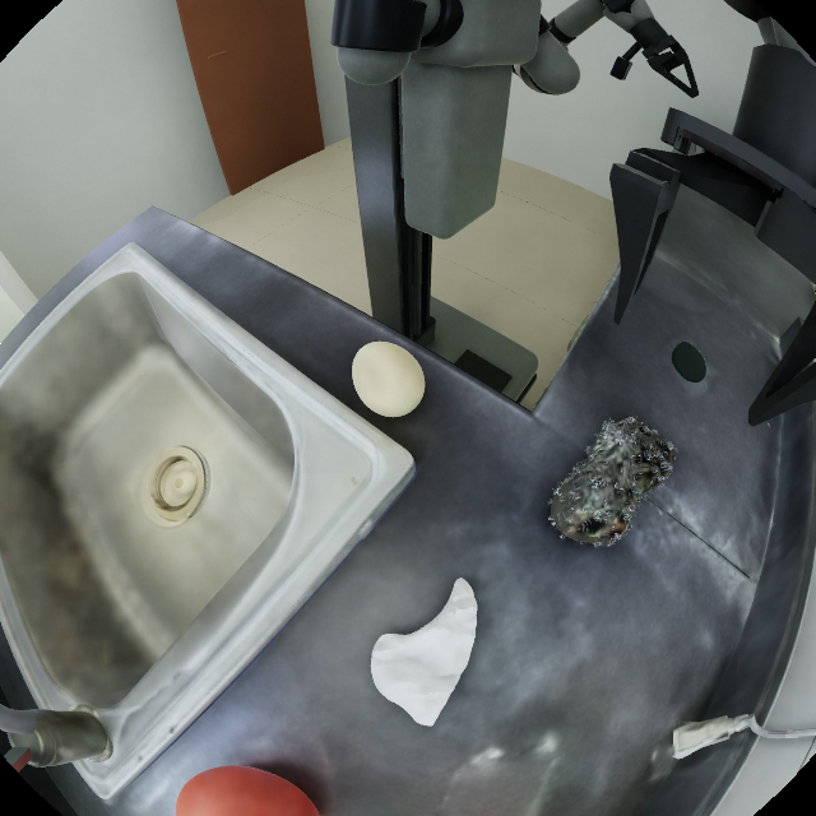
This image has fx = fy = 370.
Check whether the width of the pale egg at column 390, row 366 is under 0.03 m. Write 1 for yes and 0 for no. 0
